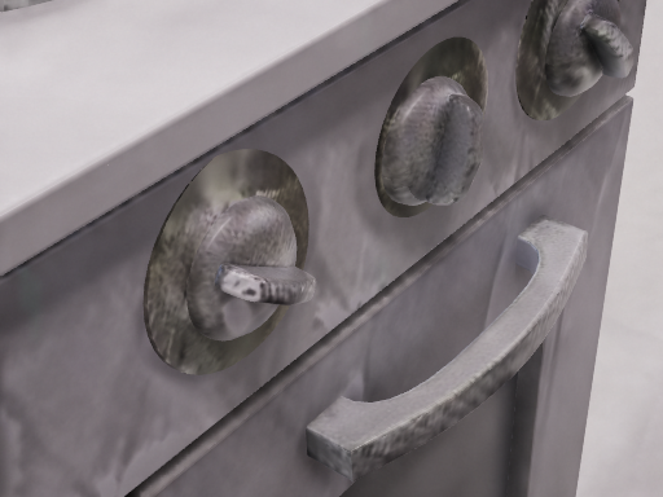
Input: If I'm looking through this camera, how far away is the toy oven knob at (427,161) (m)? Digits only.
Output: 0.317
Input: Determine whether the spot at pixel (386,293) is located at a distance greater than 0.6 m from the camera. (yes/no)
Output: No.
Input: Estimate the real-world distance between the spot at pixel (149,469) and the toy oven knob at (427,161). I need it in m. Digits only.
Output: 0.106
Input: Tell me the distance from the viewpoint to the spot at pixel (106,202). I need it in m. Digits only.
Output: 0.232
